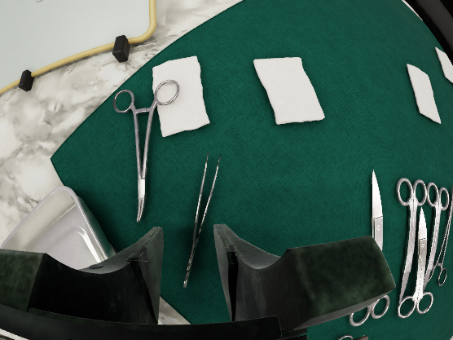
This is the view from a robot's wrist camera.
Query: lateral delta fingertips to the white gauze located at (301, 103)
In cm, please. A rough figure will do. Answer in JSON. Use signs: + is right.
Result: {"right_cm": 10}
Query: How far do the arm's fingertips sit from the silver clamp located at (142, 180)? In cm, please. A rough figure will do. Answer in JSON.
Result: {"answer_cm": 6}
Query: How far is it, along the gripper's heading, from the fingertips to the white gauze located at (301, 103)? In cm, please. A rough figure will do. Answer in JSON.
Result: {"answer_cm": 9}
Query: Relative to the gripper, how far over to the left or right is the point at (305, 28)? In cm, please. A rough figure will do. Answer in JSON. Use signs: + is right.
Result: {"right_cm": 13}
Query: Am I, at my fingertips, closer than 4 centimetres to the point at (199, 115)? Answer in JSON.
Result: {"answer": false}
